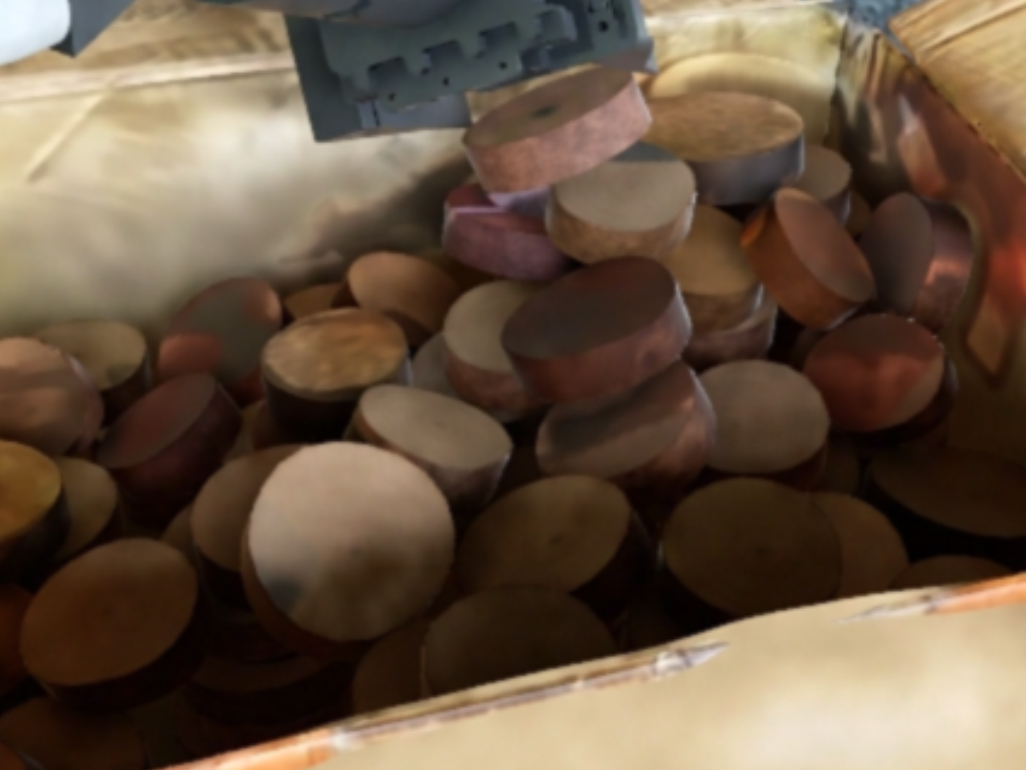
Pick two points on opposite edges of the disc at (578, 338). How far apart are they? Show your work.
Real size ~ 6.2 cm
Edge pixels: (511, 366), (680, 296)
Size in the image = sqrt((680 - 511)**2 + (366 - 296)**2) = 183 px
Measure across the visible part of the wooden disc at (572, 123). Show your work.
Real size ~ 6.7 cm
Edge pixels: (473, 166), (641, 94)
Size in the image = sqrt((641 - 473)**2 + (166 - 94)**2) = 183 px
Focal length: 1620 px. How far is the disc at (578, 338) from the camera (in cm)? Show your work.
Distance from the camera = focal length * real size / size in the image = 1620 * 6.2 / 183 = 54.9 cm
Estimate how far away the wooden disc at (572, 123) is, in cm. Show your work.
Distance from the camera = focal length * real size / size in the image = 1620 * 6.7 / 183 = 59.3 cm
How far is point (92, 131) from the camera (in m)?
0.604
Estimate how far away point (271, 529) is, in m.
0.483
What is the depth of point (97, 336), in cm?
64.6
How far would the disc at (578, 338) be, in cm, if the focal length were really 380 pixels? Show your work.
Distance from the camera = focal length * real size / size in the image = 380 * 6.2 / 183 = 12.9 cm
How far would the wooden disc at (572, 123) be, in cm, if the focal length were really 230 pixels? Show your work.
Distance from the camera = focal length * real size / size in the image = 230 * 6.7 / 183 = 8.4 cm
